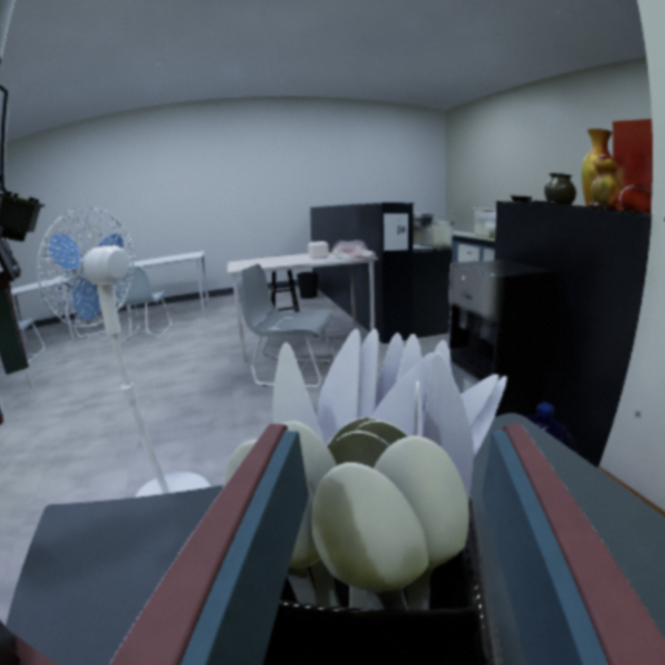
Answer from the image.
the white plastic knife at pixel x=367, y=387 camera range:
17 centimetres
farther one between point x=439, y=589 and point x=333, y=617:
point x=439, y=589
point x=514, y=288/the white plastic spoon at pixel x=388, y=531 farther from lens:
point x=514, y=288
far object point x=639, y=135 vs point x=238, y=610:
point x=639, y=135
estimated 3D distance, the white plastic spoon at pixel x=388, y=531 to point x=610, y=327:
129 centimetres
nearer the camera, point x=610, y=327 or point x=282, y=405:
point x=282, y=405
